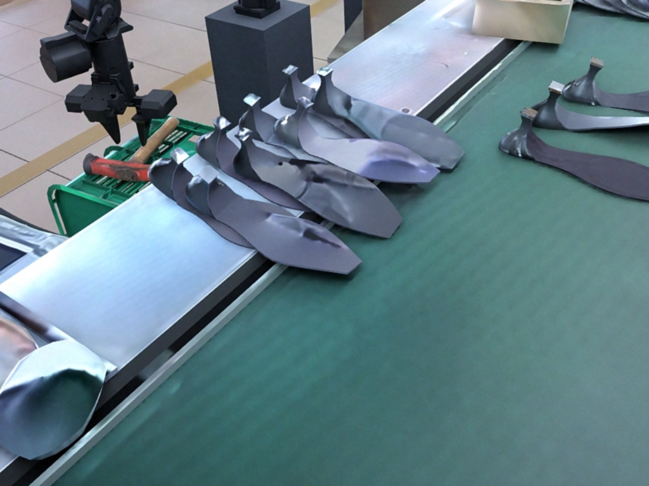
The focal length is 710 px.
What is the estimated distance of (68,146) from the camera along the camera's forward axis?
261.9 cm

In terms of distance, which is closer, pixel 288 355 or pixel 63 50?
pixel 288 355

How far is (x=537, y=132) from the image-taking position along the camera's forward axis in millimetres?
970

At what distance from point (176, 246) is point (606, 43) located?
2.683 feet

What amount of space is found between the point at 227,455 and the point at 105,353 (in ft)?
0.53

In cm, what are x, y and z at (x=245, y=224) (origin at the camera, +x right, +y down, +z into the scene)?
(-8.9, -2.1, 80.0)

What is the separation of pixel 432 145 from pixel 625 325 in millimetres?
348

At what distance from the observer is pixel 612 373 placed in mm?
638

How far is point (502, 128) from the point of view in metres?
0.98

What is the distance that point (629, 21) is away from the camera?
4.113ft

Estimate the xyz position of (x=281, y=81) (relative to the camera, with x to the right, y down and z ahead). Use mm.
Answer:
(-81, -307, 1350)

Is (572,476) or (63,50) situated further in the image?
(63,50)

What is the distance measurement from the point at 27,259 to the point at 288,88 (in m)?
0.47

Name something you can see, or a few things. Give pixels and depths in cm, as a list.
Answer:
- red hammer [137, 162]: 129.3 cm
- heeled sole [632, 184]: 85.5 cm

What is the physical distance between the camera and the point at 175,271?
74.9 cm

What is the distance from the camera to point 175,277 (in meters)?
0.74

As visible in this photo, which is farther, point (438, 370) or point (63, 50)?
point (63, 50)

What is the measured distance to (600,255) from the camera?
2.506 ft
